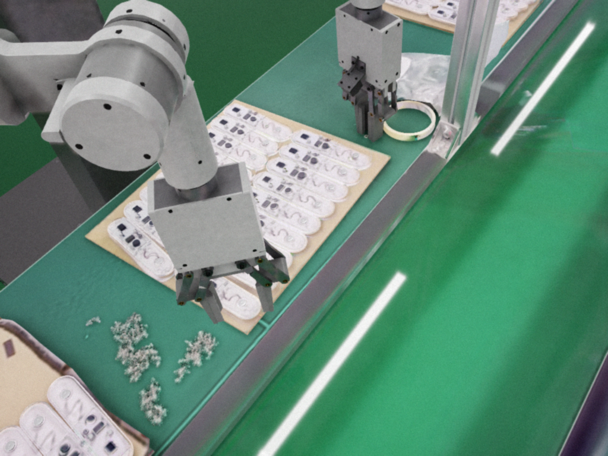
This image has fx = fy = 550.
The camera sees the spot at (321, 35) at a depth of 111.9 centimetres.
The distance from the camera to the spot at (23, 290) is 78.9 centimetres.
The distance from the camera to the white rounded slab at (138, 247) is 79.9 centimetres.
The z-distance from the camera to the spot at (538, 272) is 75.4 centimetres.
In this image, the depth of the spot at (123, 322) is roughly 74.1 centimetres.
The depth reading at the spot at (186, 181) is 45.3 centimetres.
